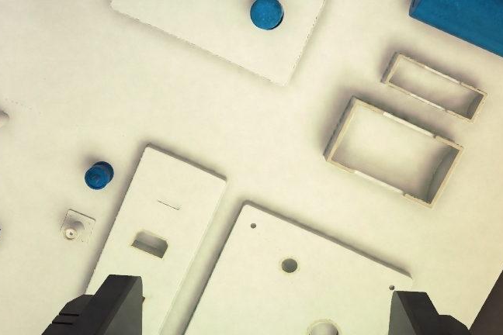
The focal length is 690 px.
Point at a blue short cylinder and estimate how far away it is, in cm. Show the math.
Position in the image: (273, 11)
Edges: (250, 14), (282, 14)
Size in pixels = 282 − 250 = 32 px
True size ≈ 1.6 cm
Depth = focal length × true size / size in pixels = 690 × 1.6 / 32 = 34.5 cm
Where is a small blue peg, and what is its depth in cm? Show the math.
Position in the image: (95, 177)
Edges: (88, 186), (110, 164)
Size in pixels = √((110 − 88)² + (186 − 164)²) = 31 px
True size ≈ 1.9 cm
Depth = focal length × true size / size in pixels = 690 × 1.9 / 31 = 42.3 cm
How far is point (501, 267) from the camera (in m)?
0.414
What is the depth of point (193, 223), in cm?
40.5
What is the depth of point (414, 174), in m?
0.401
